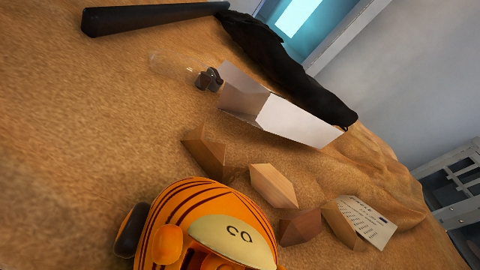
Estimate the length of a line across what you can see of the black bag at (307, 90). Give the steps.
Physical size ~ 31.7 cm
Edge pixels: (235, 21), (347, 128)
Size in pixels = sqrt((347 - 235)**2 + (128 - 21)**2) = 155 px
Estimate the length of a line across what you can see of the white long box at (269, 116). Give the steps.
Physical size ~ 3.8 cm
Edge pixels: (262, 129), (282, 96)
Size in pixels = sqrt((282 - 262)**2 + (129 - 96)**2) = 39 px
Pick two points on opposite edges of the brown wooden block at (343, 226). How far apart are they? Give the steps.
Physical size ~ 2.2 cm
Edge pixels: (335, 233), (350, 222)
Size in pixels = sqrt((350 - 335)**2 + (233 - 222)**2) = 19 px
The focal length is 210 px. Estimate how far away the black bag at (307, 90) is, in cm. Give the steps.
Distance from the camera = focal length * physical size / size in pixels = 210 * 31.7 / 155 = 42.9 cm
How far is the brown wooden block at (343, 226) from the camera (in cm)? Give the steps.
Distance from the camera = focal length * physical size / size in pixels = 210 * 2.2 / 19 = 24.3 cm
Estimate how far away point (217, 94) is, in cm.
28.5
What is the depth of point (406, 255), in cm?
31.9
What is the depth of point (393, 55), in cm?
157.4
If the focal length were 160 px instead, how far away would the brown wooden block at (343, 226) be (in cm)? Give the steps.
Distance from the camera = focal length * physical size / size in pixels = 160 * 2.2 / 19 = 18.5 cm
